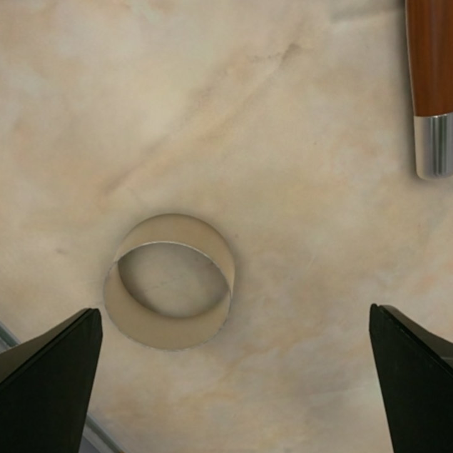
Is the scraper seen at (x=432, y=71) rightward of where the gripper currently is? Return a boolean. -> true
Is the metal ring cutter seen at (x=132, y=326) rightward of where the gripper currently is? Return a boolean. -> false
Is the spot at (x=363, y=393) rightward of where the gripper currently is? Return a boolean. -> true
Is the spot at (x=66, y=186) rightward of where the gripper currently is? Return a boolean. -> false
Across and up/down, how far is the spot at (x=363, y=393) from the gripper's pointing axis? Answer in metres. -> 0.089m to the right, 0.090m down
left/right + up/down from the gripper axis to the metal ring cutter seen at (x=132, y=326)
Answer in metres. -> 0.057m to the left, 0.026m down
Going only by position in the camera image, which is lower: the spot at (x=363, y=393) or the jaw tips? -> the spot at (x=363, y=393)
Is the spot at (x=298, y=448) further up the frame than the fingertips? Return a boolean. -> false
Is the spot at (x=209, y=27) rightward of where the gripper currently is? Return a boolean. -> false
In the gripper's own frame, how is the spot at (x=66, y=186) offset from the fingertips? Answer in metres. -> 0.091m to the left, 0.052m up, 0.092m forward
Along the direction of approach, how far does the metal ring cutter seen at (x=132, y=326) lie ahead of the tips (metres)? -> 0.086m
